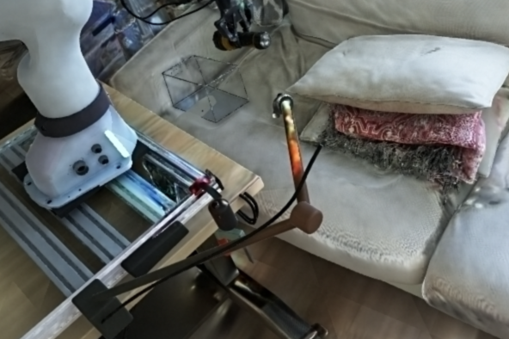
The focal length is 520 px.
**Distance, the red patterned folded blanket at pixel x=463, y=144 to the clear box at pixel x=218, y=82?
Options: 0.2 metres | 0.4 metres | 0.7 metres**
0.7 metres

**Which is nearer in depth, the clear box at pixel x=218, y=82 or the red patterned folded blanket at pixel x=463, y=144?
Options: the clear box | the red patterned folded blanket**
the red patterned folded blanket

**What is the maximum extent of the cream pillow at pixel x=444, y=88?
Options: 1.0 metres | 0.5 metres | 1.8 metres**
0.5 metres

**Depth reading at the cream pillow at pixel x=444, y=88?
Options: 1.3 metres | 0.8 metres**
1.3 metres

